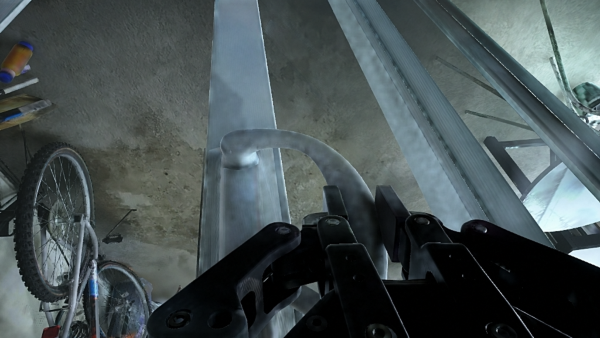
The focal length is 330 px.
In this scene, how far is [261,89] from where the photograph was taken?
0.309 metres

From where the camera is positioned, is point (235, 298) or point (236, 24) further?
point (236, 24)

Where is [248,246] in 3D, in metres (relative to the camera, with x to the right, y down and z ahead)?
(-0.017, 0.025, 0.107)

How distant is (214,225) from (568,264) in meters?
0.166

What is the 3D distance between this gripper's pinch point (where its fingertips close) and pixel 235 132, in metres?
0.096

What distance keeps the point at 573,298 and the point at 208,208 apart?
183 millimetres

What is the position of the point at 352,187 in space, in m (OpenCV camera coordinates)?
(0.027, 0.010, 0.171)

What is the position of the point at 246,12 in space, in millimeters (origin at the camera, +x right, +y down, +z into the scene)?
(-69, -200, 419)

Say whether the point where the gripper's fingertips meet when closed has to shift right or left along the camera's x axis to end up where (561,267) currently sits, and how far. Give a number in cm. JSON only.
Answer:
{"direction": "right", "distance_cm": 4.7}

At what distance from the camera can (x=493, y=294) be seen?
0.254 ft

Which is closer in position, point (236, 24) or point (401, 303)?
point (401, 303)

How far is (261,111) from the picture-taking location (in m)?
0.287

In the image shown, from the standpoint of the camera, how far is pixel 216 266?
0.318ft

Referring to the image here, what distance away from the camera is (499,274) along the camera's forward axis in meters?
0.117

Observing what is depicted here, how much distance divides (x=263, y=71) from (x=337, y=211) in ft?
0.756

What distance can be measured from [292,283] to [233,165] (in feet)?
0.383

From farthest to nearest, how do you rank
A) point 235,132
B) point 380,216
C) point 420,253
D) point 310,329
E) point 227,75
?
point 227,75 > point 235,132 > point 380,216 > point 420,253 > point 310,329

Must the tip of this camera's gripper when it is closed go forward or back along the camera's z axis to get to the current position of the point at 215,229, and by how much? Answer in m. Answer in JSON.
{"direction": "forward", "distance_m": 0.027}

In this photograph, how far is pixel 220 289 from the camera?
0.087m

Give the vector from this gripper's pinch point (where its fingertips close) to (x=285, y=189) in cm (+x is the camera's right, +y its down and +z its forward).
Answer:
(-3.9, -0.3, 6.2)

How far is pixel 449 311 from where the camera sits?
82 mm

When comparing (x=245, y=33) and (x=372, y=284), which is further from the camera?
(x=245, y=33)

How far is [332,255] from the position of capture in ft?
0.312

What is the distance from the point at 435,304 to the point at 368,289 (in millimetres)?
19

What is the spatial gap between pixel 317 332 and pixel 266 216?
128 millimetres

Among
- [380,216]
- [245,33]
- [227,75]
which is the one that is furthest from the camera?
[245,33]

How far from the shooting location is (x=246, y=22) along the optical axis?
40.0 centimetres
